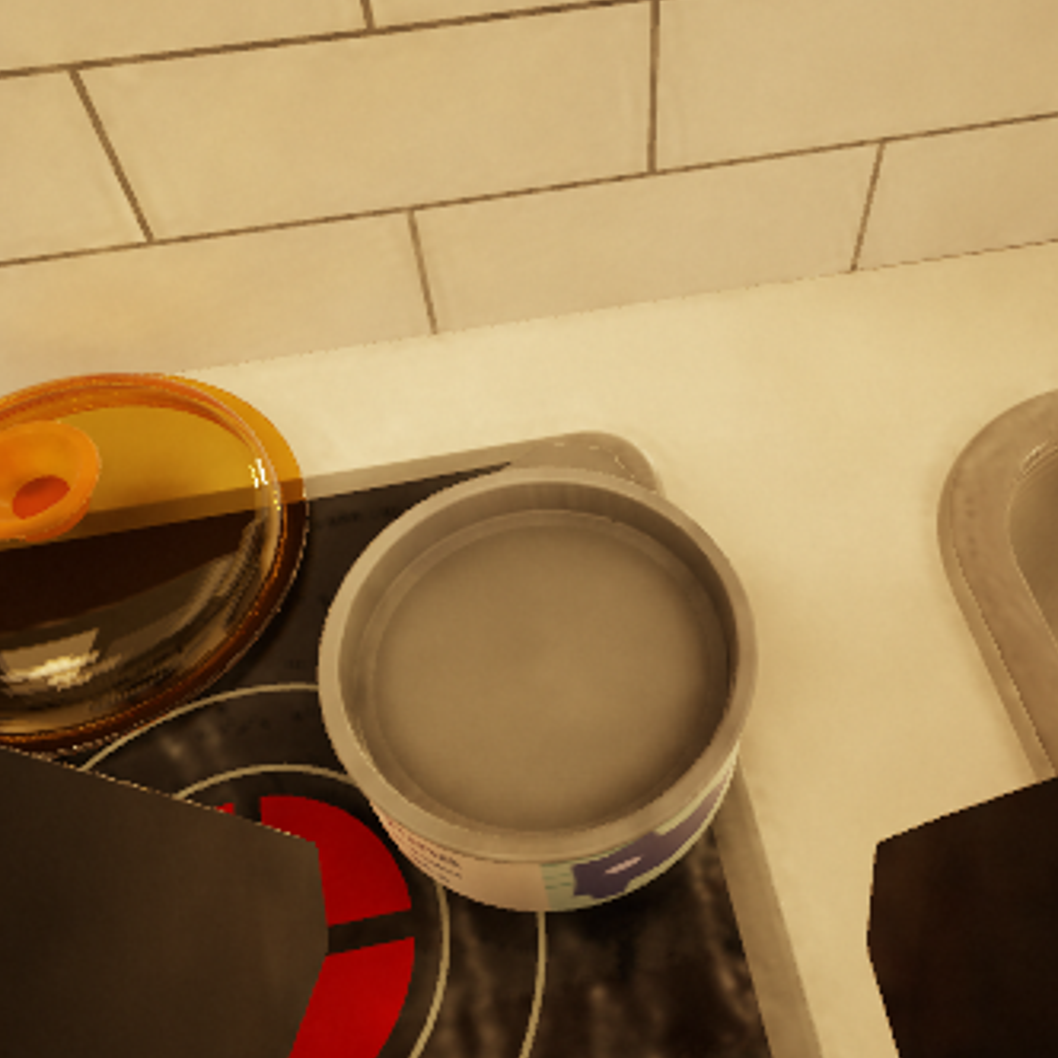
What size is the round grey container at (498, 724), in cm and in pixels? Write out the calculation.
Actual span ~ 6.9 cm
Edges: (425, 500), (672, 863)
Span in the image = sqrt((672 - 425)**2 + (863 - 500)**2) = 439 px
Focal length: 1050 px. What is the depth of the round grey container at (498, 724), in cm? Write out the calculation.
Distance = focal length * actual span / span in the image = 1050 * 6.9 / 439 = 16.5 cm
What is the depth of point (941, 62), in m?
0.208
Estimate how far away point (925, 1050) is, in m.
0.078
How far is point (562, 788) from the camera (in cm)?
15.3
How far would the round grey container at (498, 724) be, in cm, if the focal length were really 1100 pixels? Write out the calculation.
Distance = focal length * actual span / span in the image = 1100 * 6.9 / 439 = 17.3 cm
